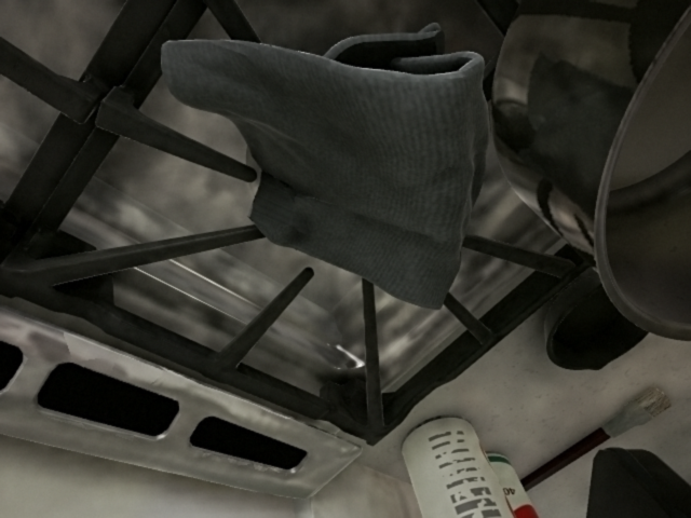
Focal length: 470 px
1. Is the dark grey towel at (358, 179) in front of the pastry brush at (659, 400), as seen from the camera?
Yes.
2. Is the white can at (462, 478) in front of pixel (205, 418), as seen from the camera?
No.
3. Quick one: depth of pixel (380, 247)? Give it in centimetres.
Approximately 22.1 cm.
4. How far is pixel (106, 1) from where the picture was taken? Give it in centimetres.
Approximately 24.0 cm.
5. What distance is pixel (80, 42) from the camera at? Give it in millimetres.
Approximately 248 mm.
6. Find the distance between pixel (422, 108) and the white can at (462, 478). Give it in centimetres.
Approximately 33.9 cm.
